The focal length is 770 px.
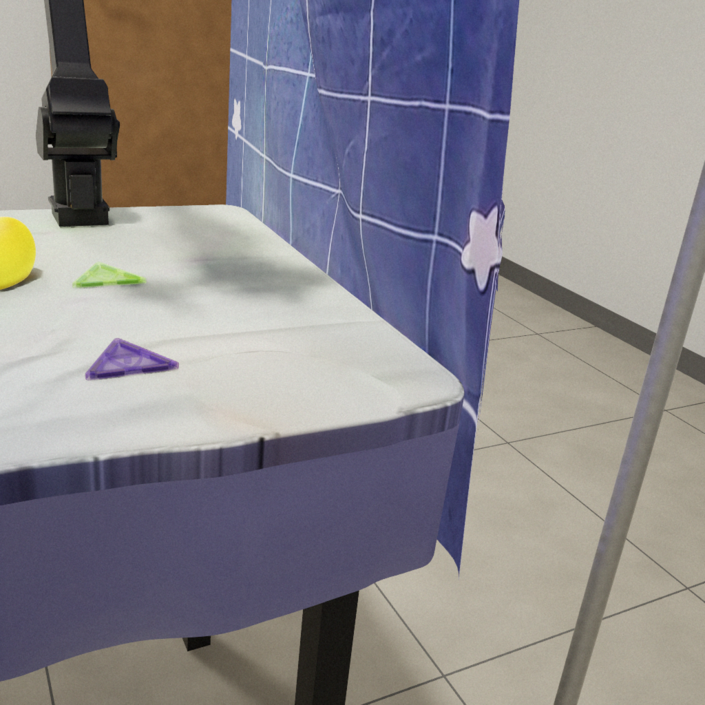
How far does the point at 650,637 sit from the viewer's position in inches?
56.64

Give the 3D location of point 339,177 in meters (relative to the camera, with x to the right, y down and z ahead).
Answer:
(-0.014, -0.194, 0.857)

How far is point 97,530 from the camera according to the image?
20.42 inches

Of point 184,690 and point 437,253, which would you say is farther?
point 184,690

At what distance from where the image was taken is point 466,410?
2.252 feet

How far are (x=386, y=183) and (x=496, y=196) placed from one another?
0.156 meters

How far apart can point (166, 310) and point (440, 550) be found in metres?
1.059

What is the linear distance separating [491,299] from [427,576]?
1.044 m

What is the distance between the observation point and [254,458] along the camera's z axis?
538 millimetres

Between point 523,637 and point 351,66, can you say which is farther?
point 523,637

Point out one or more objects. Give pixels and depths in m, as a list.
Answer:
- purple triangle tile (121,356): 0.618 m
- lime green triangle tile (95,275): 0.782 m

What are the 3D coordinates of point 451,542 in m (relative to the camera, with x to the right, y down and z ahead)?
(0.096, 0.184, 0.748)

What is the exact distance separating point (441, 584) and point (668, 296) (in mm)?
1088

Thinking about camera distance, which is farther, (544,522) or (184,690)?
(544,522)

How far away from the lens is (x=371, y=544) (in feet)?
2.080

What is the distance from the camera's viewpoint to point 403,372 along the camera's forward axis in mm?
654

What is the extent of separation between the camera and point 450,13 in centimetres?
62.9

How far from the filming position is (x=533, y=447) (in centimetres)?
204.8
